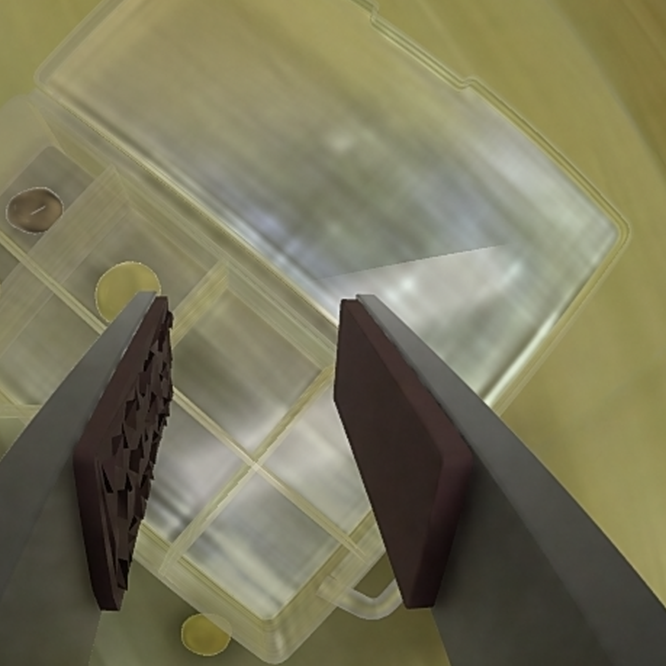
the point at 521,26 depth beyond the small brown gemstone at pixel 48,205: 1.9 inches
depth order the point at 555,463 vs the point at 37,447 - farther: the point at 555,463
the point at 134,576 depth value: 5.1 inches
